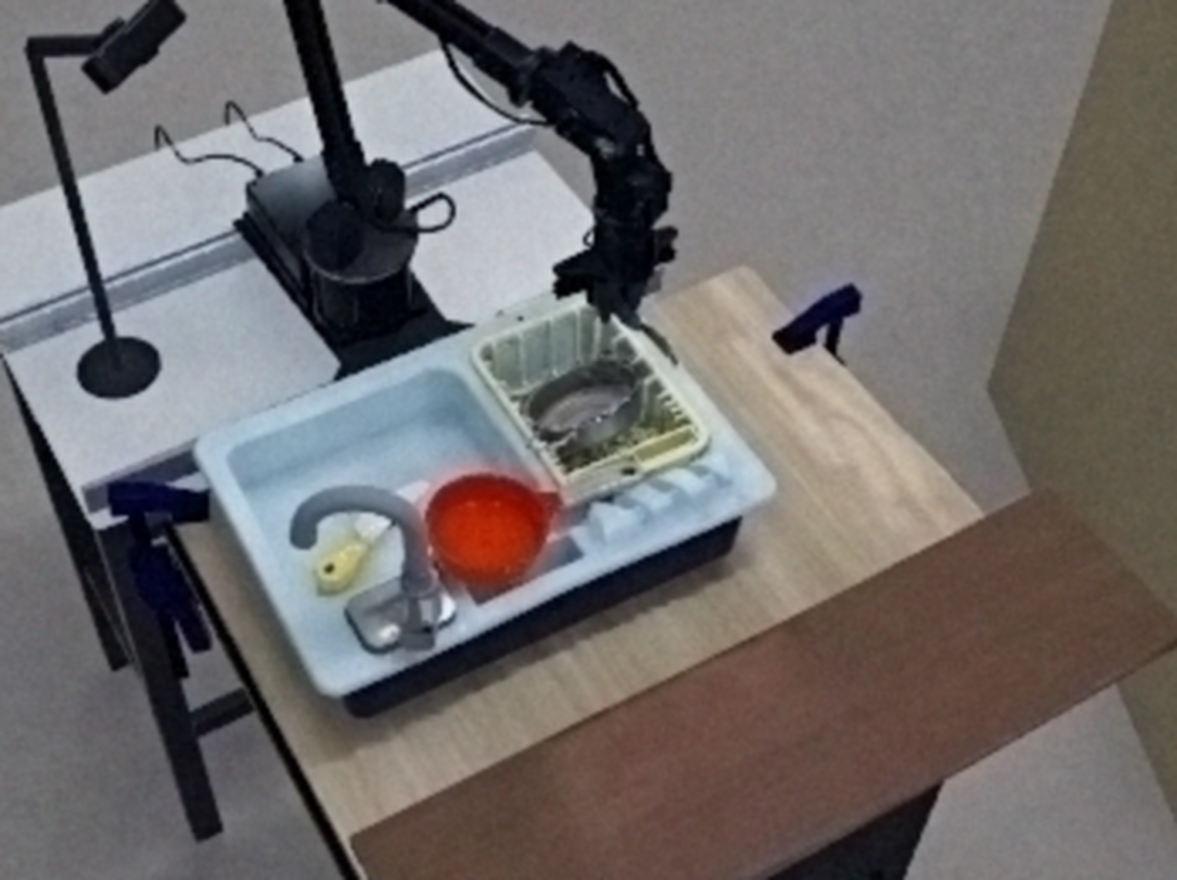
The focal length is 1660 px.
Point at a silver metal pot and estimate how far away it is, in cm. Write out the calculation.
Position in the image: (568, 396)
Edge pixels: (523, 418), (640, 389)
Size in the image = sqrt((640 - 523)^2 + (418 - 389)^2) = 121 px
Real size ≈ 9.9 cm
Depth = focal length * real size / size in the image = 1660 * 9.9 / 121 = 135.8 cm
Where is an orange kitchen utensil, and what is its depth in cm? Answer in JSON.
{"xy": [473, 534], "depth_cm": 125.8}
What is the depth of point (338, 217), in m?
1.374
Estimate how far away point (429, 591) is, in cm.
117.5
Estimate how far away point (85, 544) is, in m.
1.974
